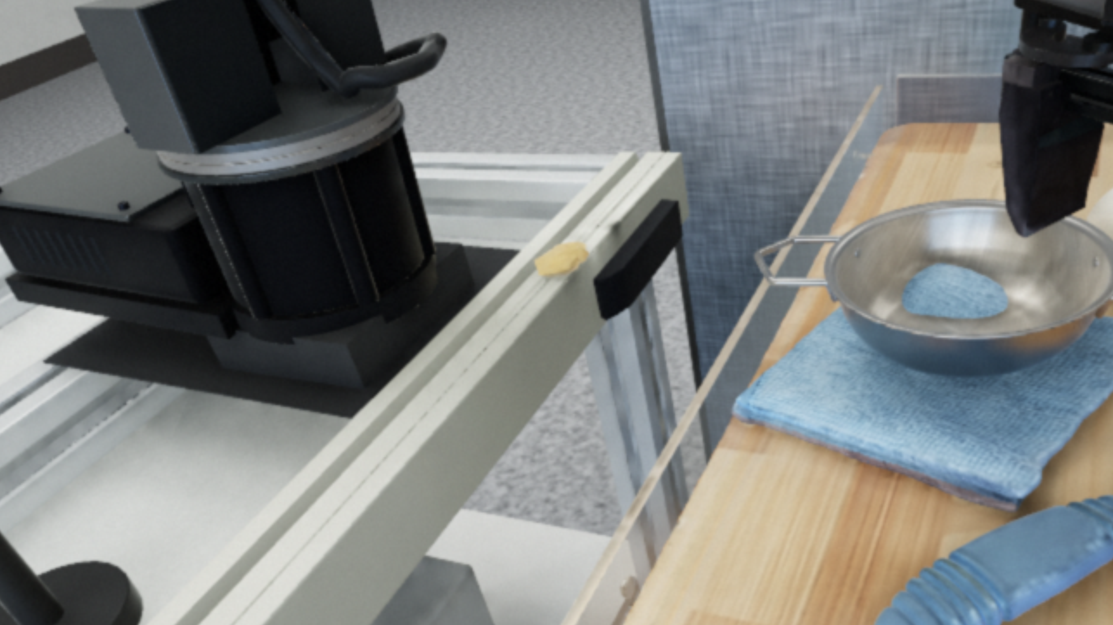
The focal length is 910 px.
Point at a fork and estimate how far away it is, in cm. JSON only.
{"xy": [970, 573], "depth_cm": 23.4}
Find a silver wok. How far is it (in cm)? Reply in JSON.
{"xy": [970, 234], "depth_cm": 35.4}
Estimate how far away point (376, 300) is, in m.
0.370
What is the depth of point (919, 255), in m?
0.358
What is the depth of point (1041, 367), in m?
0.311
